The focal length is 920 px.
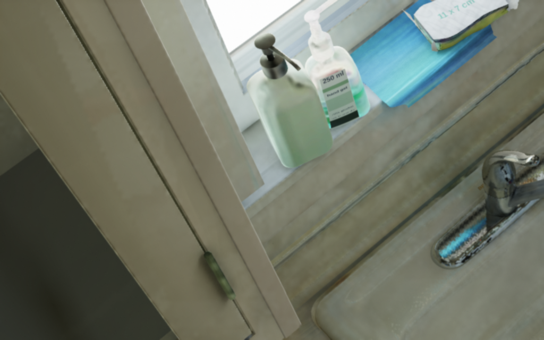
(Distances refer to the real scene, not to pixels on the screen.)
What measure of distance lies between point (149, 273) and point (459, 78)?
0.775 meters

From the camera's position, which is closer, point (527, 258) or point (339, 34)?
point (339, 34)

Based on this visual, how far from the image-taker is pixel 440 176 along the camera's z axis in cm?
142.5

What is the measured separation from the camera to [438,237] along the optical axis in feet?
4.454

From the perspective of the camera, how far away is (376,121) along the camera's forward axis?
1.239 metres

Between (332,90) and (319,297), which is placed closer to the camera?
(332,90)

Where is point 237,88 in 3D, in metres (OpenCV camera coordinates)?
(-0.045, -0.104, 1.183)

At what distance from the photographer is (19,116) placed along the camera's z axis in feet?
1.656

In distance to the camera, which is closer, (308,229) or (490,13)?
(490,13)

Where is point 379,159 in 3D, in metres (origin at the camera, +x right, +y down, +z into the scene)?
(0.155, -0.015, 1.333)

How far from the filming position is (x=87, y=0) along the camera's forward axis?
0.490m

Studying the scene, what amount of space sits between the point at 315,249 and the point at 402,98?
10.72 inches

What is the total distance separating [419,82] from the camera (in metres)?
1.204

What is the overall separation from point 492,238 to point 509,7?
332 mm

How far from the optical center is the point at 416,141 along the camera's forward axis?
1.365 m

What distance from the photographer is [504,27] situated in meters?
1.306

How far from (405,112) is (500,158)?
142mm
